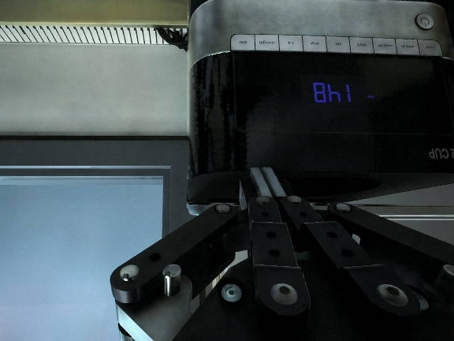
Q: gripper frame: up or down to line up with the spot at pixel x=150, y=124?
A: down
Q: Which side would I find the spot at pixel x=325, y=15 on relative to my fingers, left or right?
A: right
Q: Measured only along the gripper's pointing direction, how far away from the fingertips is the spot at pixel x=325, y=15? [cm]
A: 7.2
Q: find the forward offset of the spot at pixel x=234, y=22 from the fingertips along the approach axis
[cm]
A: 6.4
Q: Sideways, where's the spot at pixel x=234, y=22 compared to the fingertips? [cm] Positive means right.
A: -1.5
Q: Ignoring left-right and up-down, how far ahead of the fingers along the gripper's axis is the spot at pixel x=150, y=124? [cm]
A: 39.0
